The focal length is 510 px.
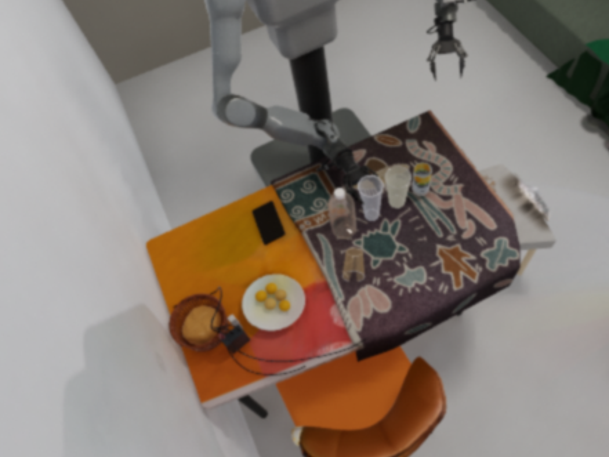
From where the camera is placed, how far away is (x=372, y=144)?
187.7 cm

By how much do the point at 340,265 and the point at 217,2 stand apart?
2.792ft

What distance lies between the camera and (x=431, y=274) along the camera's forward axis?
159.5 cm

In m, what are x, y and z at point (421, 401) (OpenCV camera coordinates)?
(0.323, 0.472, 1.364)

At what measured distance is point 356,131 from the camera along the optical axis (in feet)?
8.086

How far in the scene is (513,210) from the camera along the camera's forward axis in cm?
197.6

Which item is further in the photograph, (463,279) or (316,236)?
(316,236)

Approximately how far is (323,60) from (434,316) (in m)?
0.960

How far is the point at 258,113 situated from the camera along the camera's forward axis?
5.156 ft

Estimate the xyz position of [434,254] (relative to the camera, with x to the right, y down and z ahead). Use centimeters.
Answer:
(42.5, 8.5, 162.7)

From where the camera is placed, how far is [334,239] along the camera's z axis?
1708mm

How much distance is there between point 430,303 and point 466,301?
14.5cm

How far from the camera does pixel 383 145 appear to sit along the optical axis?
6.124ft

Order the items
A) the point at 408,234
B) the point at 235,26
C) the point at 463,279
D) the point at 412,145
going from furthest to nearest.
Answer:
the point at 412,145 > the point at 408,234 > the point at 463,279 > the point at 235,26

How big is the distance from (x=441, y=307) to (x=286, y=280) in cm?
49.5

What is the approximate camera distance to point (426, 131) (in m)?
1.871

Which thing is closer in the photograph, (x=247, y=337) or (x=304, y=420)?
(x=247, y=337)
